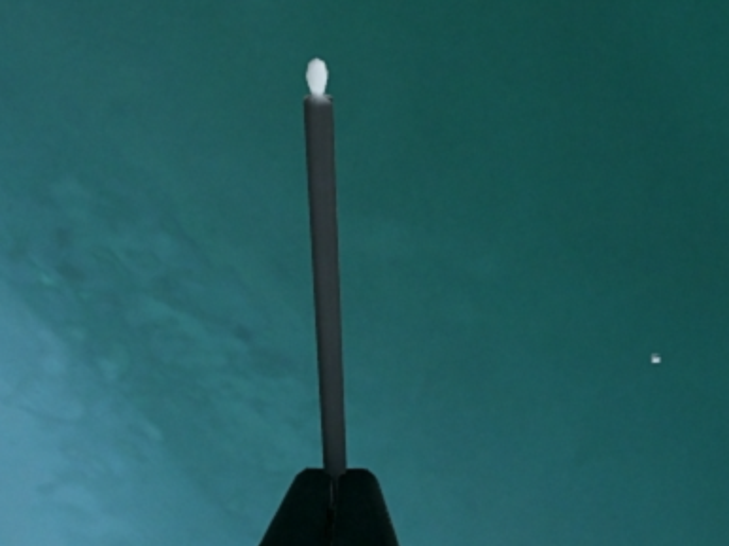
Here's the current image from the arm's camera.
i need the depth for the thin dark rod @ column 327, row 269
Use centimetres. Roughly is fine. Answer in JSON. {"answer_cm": 9}
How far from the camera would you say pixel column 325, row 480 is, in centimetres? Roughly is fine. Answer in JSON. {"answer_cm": 10}
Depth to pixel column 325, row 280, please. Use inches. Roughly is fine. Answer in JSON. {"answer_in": 3}
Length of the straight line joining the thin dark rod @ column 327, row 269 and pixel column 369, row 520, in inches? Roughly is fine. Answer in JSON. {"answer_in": 1}
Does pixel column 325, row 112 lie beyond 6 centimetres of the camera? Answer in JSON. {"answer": true}
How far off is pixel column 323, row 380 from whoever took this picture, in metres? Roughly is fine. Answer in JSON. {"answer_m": 0.10}
